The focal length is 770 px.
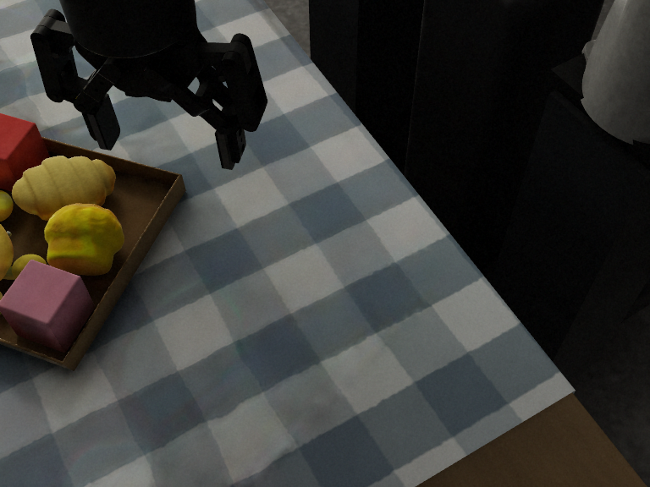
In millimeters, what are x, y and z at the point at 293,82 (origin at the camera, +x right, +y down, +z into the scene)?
(-34, -173, 828)

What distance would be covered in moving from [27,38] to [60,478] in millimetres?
520

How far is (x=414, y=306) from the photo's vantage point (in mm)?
666

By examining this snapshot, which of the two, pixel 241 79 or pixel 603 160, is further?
pixel 603 160

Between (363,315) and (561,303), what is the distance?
0.419m

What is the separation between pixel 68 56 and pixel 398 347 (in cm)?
33.9

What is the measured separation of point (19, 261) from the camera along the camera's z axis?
2.160 feet

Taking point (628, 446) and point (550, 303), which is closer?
point (550, 303)

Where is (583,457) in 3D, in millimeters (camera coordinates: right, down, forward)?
(197, 164, 589)

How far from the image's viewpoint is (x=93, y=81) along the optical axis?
490mm

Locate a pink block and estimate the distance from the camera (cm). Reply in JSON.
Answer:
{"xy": [52, 312], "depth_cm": 60.5}

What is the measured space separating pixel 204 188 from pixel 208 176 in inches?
0.64

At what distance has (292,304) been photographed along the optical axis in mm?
668

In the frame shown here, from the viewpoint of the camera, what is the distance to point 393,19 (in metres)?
1.157

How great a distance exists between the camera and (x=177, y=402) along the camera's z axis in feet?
2.024

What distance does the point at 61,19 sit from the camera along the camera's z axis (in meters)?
0.489

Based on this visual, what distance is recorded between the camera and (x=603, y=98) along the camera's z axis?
76.0cm
